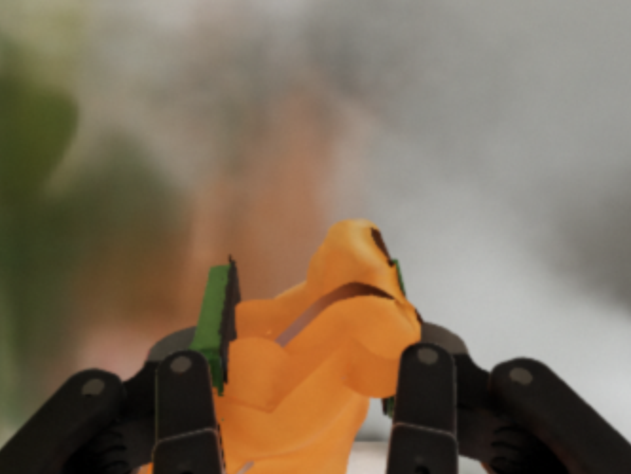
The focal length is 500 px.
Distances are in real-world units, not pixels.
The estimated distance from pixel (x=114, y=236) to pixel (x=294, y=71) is 10 centimetres.
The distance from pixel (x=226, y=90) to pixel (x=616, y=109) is 15 centimetres.
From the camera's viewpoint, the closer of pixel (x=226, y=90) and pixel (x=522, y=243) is pixel (x=226, y=90).
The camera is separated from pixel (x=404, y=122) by 19 centimetres.
